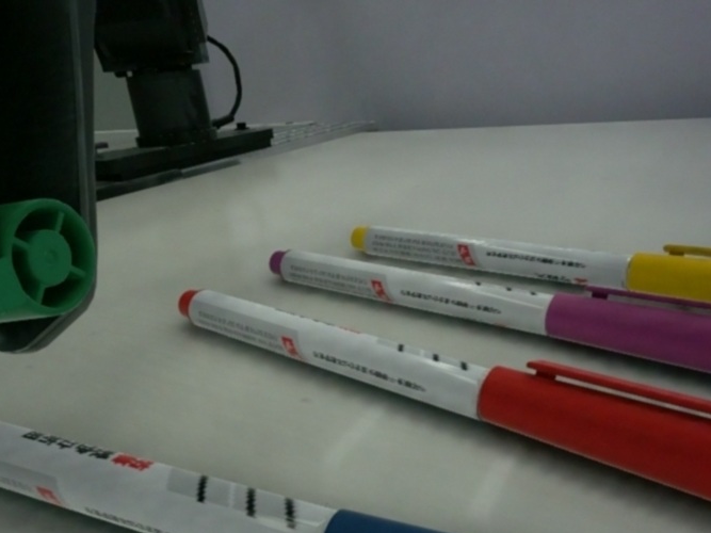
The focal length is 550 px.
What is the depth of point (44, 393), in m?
0.137
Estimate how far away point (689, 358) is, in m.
0.113
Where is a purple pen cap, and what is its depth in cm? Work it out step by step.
Location: (619, 321)
Edges: (643, 357), (657, 295)
Size in the image = sqrt((657 - 643)**2 + (357 - 295)**2) = 64 px
Real size ~ 1.4 cm
Distance from the camera = focal length * real size / size in the image = 550 * 1.4 / 64 = 12.0 cm
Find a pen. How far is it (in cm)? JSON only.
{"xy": [20, 451], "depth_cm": 9.6}
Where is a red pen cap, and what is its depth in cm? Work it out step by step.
Location: (626, 440)
Edges: (608, 464), (637, 382)
Size in the image = sqrt((637 - 608)**2 + (464 - 382)**2) = 87 px
Real size ~ 1.4 cm
Distance from the camera = focal length * real size / size in the image = 550 * 1.4 / 87 = 8.9 cm
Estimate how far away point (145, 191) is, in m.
0.417
